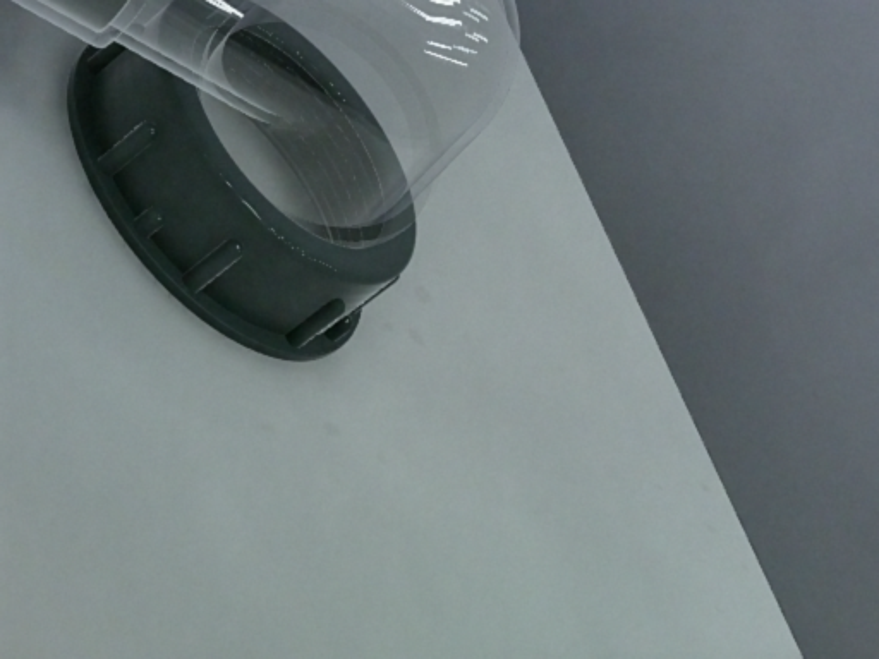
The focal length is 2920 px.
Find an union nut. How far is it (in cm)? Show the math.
Location: (182, 223)
Opposite edges: (68, 123), (363, 306)
Size in pixels = √((363 - 68)² + (306 - 123)²) = 347 px
Real size ≈ 5.9 cm
Distance from the camera = focal length × real size / size in pixels = 2920 × 5.9 / 347 = 49.6 cm
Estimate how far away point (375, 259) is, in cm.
50.3
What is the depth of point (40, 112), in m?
0.49
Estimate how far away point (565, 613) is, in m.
0.53
